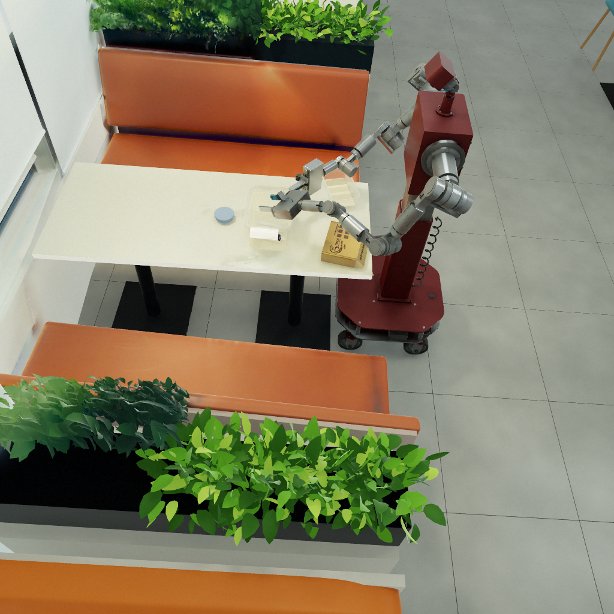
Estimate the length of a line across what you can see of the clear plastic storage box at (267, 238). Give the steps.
Actual span ≈ 15.4 cm
Endpoints: (248, 237), (285, 239)
Apparent span = sqrt((285 - 248)^2 + (239 - 237)^2) = 37 px
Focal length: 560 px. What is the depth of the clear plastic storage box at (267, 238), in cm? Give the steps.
Distance = focal length * actual span / apparent span = 560 * 15.4 / 37 = 233.1 cm
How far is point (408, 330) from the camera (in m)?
2.679
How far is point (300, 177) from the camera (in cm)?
242.1
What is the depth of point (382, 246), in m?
1.997
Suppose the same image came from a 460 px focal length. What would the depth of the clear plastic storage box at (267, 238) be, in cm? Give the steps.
Distance = focal length * actual span / apparent span = 460 * 15.4 / 37 = 191.5 cm
